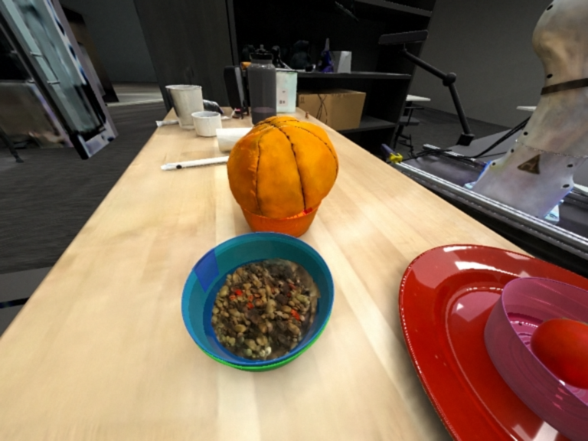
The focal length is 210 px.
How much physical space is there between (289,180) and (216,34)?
1.25 metres

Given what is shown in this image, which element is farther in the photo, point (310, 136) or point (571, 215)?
point (571, 215)

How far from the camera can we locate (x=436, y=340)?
0.575ft

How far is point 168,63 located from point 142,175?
0.94m

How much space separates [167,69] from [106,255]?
3.795ft

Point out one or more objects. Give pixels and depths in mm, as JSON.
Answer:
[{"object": "dark grey water bottle", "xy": [261, 102], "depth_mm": 690}, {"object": "plush pumpkin", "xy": [259, 183], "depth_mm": 208}, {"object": "tall cup", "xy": [191, 96], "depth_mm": 612}]

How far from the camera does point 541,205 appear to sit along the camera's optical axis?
0.44m

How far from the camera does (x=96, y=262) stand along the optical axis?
242 millimetres

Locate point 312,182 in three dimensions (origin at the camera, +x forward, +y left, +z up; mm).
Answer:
(216, -20, 40)

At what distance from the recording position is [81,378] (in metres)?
0.16

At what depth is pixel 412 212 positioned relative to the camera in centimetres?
35.6

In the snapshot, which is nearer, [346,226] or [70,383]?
[70,383]

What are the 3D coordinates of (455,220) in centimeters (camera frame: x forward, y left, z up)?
(34.5, -26.9, 0.1)

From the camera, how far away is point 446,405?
13.6 cm

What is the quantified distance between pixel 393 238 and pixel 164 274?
0.30m

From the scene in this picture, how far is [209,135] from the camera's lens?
0.61 meters

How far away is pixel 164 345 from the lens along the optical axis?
0.18 metres

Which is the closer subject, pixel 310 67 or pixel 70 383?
pixel 70 383
